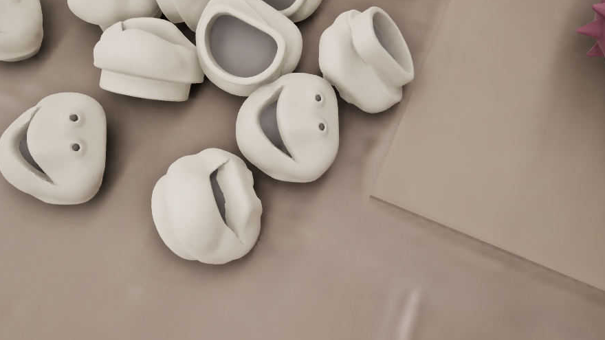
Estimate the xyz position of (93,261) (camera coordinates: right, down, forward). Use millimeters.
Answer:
(-49, 21, 119)

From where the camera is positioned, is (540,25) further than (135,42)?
Yes

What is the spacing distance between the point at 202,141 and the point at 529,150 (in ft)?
0.28

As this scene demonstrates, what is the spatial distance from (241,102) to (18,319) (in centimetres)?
7.2

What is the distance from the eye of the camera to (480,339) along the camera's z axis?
0.366 feet

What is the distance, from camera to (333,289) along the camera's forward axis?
0.12m

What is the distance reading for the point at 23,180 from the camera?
0.11m

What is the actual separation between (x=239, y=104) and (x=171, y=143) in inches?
0.79

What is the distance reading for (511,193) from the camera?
0.12 m

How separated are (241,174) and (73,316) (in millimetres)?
51

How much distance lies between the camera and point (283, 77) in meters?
0.11

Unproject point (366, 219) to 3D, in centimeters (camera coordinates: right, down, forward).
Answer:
(1.6, 1.2, 12.0)

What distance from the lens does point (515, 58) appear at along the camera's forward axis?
0.420ft

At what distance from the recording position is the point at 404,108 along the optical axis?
12.8 cm

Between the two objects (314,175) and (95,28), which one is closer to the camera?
(314,175)

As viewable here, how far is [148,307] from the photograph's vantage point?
11.6 cm

